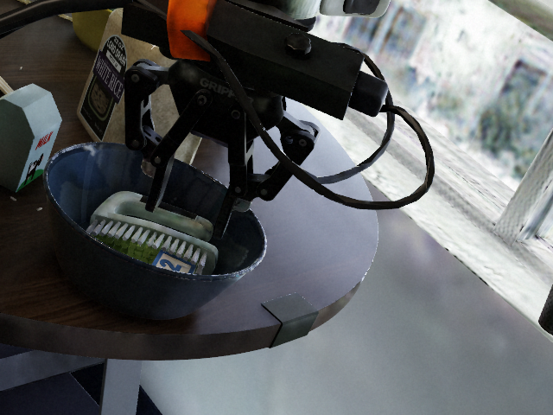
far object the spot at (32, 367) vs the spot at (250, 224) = The spot at (32, 367).
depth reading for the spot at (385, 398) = 1.640 metres.
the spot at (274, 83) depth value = 0.570 metres.
